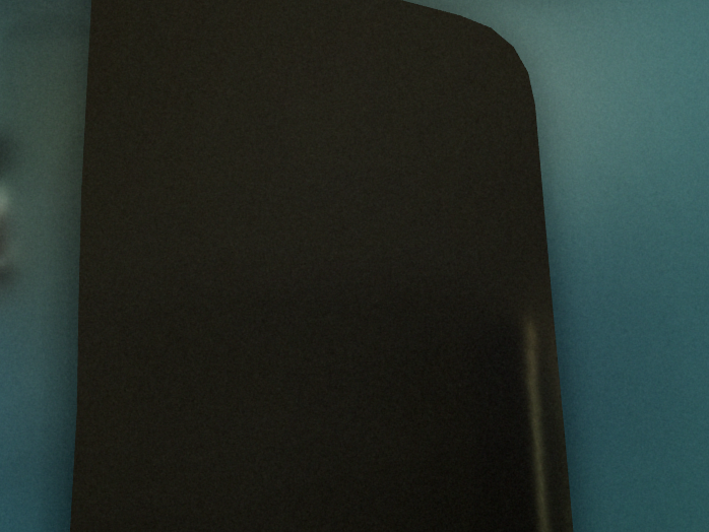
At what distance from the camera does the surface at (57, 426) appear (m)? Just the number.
0.10
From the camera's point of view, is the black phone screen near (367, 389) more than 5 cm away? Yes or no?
Yes
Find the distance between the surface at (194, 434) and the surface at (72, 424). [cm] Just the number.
3
